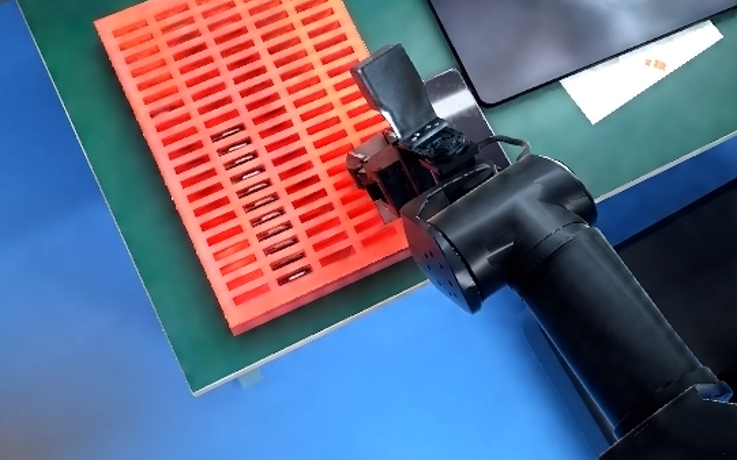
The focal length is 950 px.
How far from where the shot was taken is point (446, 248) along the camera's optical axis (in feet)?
2.22

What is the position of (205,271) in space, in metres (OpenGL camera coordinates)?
(-0.167, -0.043, -0.976)

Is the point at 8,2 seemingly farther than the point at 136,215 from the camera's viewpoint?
Yes

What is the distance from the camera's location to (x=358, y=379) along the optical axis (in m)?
1.79

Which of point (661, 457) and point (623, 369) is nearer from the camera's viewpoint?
point (661, 457)

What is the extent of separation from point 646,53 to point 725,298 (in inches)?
26.87

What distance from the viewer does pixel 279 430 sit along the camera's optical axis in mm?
1756

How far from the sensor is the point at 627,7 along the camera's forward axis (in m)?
1.12

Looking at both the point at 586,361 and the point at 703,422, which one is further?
the point at 586,361

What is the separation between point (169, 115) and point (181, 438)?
893 millimetres

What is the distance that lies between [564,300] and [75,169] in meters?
1.41

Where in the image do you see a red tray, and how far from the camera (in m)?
(249,56), 1.044 m

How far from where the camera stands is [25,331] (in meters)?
1.78

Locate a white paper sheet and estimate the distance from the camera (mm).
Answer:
(620, 76), 1112 mm

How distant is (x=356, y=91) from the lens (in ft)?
3.41

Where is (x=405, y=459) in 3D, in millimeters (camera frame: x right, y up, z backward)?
(68, -425, -1755)

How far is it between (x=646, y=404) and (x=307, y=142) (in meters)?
0.51

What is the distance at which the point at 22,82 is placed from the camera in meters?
1.91

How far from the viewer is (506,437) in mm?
1775
